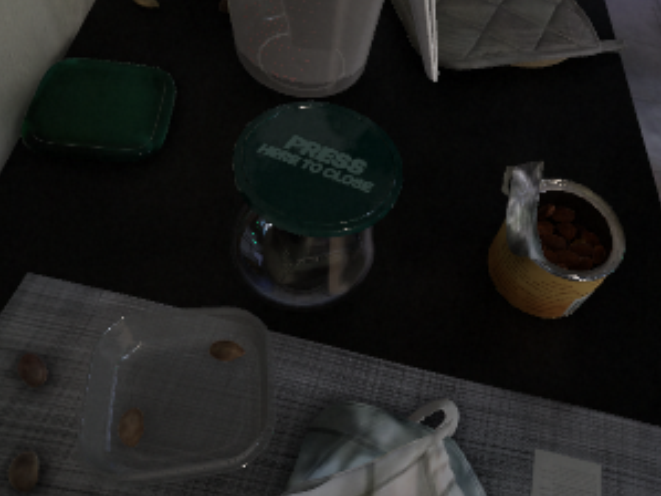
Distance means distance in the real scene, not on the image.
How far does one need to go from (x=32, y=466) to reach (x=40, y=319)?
3.33 inches

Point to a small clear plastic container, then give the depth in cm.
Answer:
(231, 419), 35.7 cm

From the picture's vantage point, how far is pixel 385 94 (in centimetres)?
51.1

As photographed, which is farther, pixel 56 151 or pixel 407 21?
pixel 407 21

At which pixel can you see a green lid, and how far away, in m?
[310, 147], 0.321 m

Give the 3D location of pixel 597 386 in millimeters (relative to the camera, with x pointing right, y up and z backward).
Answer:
(187, -98, -378)

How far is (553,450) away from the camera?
35.4 centimetres

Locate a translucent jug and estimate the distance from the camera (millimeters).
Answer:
(334, 21), 413 millimeters

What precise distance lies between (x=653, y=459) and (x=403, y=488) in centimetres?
18.5

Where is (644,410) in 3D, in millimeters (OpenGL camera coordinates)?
(219, -115, -370)

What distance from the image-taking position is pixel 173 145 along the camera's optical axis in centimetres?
46.2

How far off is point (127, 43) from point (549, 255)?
1.225ft

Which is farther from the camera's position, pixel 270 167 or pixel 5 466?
pixel 5 466

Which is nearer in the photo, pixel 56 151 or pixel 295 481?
pixel 295 481

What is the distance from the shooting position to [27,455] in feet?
1.12

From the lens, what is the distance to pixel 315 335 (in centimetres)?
38.9

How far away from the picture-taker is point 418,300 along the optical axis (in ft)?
1.33

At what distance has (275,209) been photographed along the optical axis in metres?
0.30

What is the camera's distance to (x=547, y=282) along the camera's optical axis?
36.4 centimetres

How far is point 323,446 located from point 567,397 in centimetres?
16.4
